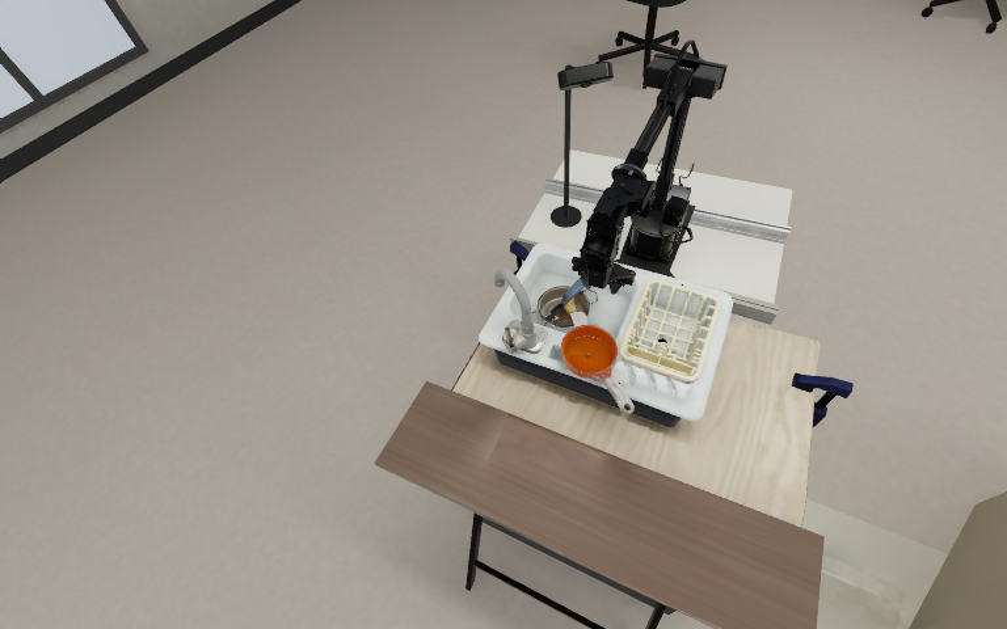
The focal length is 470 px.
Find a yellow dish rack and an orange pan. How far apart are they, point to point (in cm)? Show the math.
Yellow dish rack: at (635, 357), depth ≈ 78.4 cm
Orange pan: at (580, 351), depth ≈ 80.1 cm
Gap in the image plane ≈ 8.9 cm
Depth gap = 80.1 - 78.4 = 1.7 cm
Total distance = √(gap in the image plane² + depth gap²) = √(8.9² + 1.7²) = 9.1 cm
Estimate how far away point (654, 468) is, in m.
0.761
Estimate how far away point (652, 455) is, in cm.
77.5
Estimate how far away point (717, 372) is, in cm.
85.3
